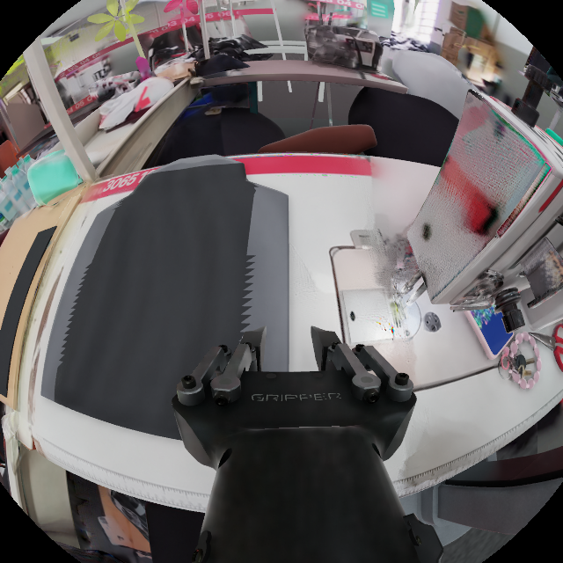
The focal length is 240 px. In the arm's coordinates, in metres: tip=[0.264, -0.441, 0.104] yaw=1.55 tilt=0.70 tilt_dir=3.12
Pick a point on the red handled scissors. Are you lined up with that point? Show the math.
Red handled scissors: pixel (544, 338)
Where the gripper would land if it went straight down: (287, 342)
Gap right in the image ≈ 0.428 m
Gap up in the image ≈ -0.037 m
Image right, in the arm's axes = (cos(yaw), sin(yaw)) = (cos(1.55), sin(1.55)) = (0.021, 1.000)
Image up, in the arm's axes = (-sin(yaw), cos(yaw)) = (-1.000, 0.021)
Move = gap right · image right + gap up · image up = 0.428 · (0.021, 1.000) + (-0.037) · (-1.000, 0.021) = (0.046, 0.427) m
Target = tip + move = (0.264, -0.441) + (0.046, 0.427) = (0.310, -0.014) m
Length of the move = √(0.046² + 0.427²) = 0.429 m
Lined up (within 0.02 m)? 0.429 ≥ 0.02, so no
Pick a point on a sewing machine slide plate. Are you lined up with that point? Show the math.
Sewing machine slide plate: pixel (377, 321)
Where the gripper would land if it went straight down: (287, 342)
Gap right in the image ≈ 0.099 m
Gap up in the image ≈ 0.021 m
Image right, in the arm's axes = (cos(yaw), sin(yaw)) = (cos(1.55), sin(1.55)) = (0.021, 1.000)
Image up, in the arm's axes = (-sin(yaw), cos(yaw)) = (-1.000, 0.021)
Move = gap right · image right + gap up · image up = 0.099 · (0.021, 1.000) + 0.021 · (-1.000, 0.021) = (-0.019, 0.099) m
Target = tip + move = (0.264, -0.441) + (-0.019, 0.099) = (0.245, -0.342) m
Length of the move = √((-0.019)² + 0.099²) = 0.101 m
Lined up (within 0.02 m)? 0.101 ≥ 0.02, so no
